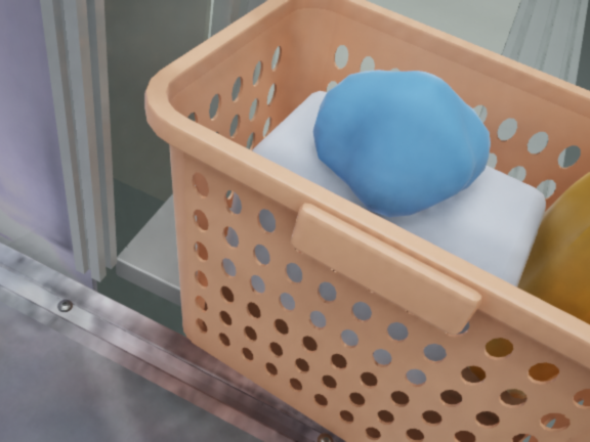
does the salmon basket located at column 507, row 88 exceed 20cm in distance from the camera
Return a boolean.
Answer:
True
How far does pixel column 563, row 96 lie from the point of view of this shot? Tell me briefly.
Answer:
Maybe 31.1cm.
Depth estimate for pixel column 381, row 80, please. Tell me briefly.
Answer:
Depth: 24.2cm.
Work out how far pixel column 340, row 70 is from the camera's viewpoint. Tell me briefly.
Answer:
Close to 36.2cm.
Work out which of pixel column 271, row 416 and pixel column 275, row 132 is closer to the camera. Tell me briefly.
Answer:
Pixel column 275, row 132, by the look of it.
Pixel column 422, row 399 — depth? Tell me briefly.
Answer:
Depth: 27.8cm.
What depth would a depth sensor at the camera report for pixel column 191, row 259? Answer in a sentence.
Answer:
That's 30.6cm.
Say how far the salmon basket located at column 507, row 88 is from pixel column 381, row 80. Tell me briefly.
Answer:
Around 11.3cm.
